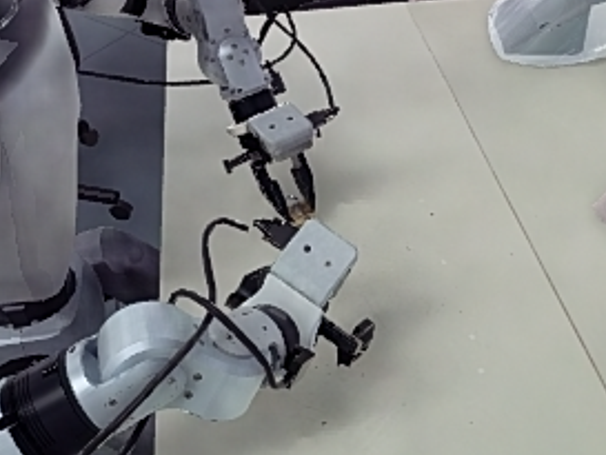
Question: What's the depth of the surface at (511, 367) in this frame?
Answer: Around 23.7 inches.

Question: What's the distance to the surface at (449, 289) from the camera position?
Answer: Around 26.3 inches.

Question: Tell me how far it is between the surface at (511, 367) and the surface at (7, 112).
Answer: Around 18.6 inches.

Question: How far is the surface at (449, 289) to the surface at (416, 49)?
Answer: Around 18.5 inches.

